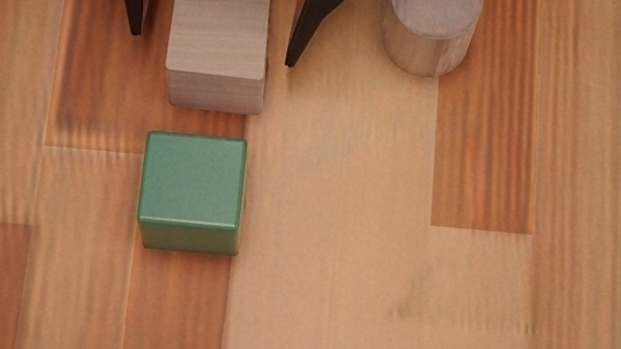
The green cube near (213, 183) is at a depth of 0.447 m.
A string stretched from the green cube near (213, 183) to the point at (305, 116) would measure 0.052 m.
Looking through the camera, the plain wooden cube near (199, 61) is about 0.458 m away.
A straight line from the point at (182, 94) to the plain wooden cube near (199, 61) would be 0.019 m long.
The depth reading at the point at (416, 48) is 0.474 m.
